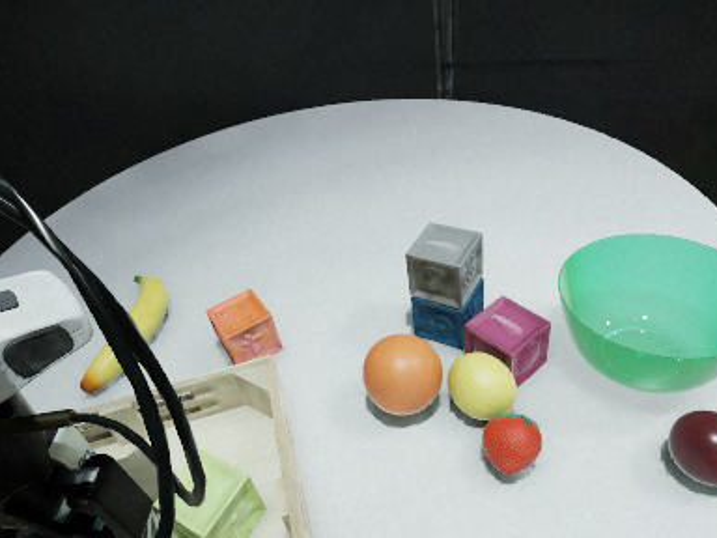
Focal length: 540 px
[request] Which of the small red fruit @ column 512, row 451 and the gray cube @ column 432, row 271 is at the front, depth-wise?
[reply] the small red fruit
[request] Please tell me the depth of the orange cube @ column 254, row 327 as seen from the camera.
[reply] 547 mm
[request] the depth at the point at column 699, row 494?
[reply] 412 mm
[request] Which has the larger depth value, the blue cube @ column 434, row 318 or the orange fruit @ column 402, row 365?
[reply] the blue cube
